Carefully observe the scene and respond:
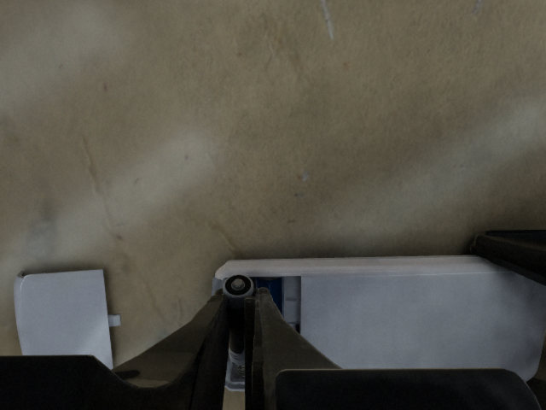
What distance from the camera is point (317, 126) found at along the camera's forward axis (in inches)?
6.23

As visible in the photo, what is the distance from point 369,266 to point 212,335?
0.076 m

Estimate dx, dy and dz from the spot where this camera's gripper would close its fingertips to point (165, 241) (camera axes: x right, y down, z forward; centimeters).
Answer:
(-3.2, -1.5, 2.5)

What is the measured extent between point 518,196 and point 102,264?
0.574ft

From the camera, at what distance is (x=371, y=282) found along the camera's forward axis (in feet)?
0.505

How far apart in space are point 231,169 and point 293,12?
6.3 centimetres

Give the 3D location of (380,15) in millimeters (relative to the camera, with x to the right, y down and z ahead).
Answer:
(40, -70, 150)

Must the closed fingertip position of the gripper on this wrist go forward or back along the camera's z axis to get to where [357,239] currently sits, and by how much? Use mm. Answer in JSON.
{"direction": "forward", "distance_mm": 29}

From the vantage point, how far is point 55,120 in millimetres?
153

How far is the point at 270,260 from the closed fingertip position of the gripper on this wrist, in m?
0.023

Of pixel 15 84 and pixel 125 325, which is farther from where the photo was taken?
pixel 125 325

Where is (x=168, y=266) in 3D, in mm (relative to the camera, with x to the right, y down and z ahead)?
(-43, 25, 168)

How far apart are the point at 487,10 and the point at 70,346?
211 mm

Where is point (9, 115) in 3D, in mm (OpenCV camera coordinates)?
(-99, -33, 151)

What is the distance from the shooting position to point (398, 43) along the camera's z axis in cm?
15.3

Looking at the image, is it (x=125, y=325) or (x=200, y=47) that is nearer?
(x=200, y=47)

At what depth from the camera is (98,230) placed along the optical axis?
16.3 centimetres

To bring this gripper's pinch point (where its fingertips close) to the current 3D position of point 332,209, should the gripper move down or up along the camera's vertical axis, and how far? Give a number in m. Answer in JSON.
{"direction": "up", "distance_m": 0.028}

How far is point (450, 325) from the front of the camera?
15.9 centimetres

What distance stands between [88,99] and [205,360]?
4.33 inches

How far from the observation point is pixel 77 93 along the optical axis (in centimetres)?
15.1

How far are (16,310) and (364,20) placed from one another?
176mm

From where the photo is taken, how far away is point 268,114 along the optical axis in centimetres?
15.6

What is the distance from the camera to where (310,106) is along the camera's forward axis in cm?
15.6

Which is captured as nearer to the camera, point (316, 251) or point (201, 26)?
point (201, 26)
